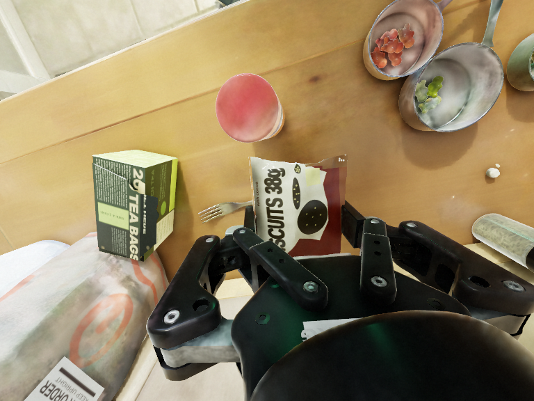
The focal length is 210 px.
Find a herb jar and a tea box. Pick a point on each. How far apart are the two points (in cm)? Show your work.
Herb jar: at (490, 232), depth ≈ 27.4 cm
Tea box: at (131, 198), depth ≈ 25.7 cm
Difference in the image plane ≈ 46.4 cm
Depth difference = 27.4 - 25.7 = 1.7 cm
Total distance = √(difference in the image plane² + depth difference²) = √(46.4² + 1.7²) = 46.4 cm
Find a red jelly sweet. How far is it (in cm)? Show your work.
Position in the image: (390, 43)
Edge pixels: (383, 43), (403, 47)
Size in pixels = √((403 - 383)² + (47 - 43)²) = 20 px
Real size ≈ 2.1 cm
Depth = focal length · real size / size in pixels = 210 · 2.1 / 20 = 22.1 cm
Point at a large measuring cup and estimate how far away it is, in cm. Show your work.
Position in the image: (472, 90)
Edge pixels: (444, 50), (493, 104)
Size in pixels = √((493 - 444)² + (104 - 50)²) = 73 px
Real size ≈ 7.8 cm
Depth = focal length · real size / size in pixels = 210 · 7.8 / 73 = 22.4 cm
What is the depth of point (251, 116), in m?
0.17
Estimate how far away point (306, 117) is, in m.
0.28
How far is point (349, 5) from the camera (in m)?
0.24
